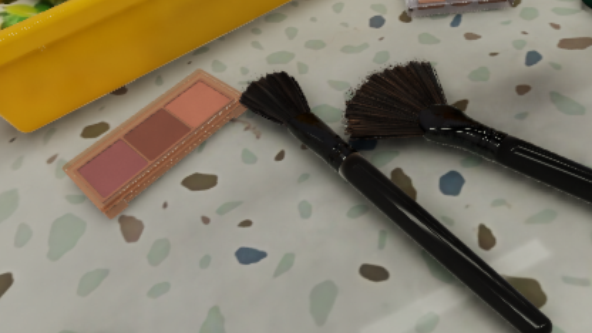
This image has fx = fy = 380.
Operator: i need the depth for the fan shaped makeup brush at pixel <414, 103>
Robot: Approx. 0.210 metres
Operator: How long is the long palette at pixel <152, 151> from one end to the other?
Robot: Approx. 0.103 metres
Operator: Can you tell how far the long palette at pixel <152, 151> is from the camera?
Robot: Approx. 0.215 metres
